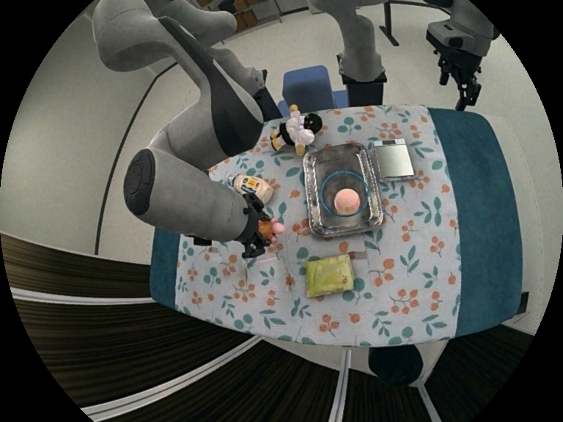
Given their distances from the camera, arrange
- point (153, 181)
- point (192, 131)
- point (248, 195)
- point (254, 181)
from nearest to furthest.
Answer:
point (153, 181) → point (192, 131) → point (248, 195) → point (254, 181)

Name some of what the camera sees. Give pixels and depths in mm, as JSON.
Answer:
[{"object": "scale", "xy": [396, 154], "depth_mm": 455}, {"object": "silver metal tray", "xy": [314, 159], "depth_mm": 548}, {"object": "pink orange ball", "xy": [347, 201], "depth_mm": 427}, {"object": "green packet", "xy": [341, 280], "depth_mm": 427}]

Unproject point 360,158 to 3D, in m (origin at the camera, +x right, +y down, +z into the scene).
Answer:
(0.221, -0.147, 0.503)

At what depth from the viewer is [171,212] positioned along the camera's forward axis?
0.18 m

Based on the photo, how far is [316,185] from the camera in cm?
53.0

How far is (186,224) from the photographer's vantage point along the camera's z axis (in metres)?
0.20

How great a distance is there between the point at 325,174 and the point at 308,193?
0.08 meters

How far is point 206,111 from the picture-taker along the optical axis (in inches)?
7.65

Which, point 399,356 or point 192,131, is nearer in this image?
point 192,131

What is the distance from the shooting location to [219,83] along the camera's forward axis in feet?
0.61

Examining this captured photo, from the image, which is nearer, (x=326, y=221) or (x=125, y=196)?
(x=125, y=196)

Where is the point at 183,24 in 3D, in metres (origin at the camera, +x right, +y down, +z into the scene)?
(-0.272, -0.518, 0.311)

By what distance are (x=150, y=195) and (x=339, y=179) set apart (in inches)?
18.09

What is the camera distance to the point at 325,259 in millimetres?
462

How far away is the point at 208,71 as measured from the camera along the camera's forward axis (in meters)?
0.18

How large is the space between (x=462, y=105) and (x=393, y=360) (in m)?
0.96

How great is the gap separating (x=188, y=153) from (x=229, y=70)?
22.57 inches

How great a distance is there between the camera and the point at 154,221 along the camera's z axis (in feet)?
0.57
